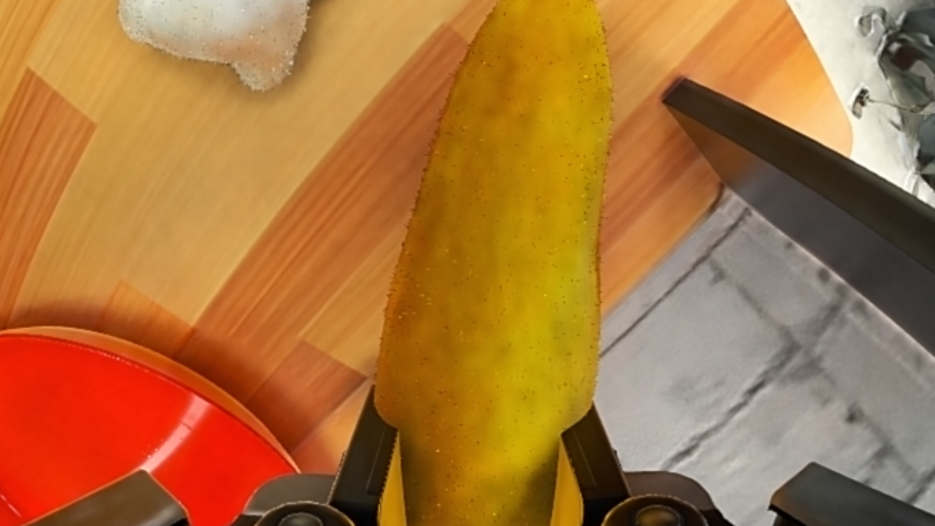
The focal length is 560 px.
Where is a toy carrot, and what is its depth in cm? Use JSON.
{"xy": [501, 284], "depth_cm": 7.0}
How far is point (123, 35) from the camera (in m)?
0.124
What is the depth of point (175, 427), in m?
0.177
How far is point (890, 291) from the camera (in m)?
0.102
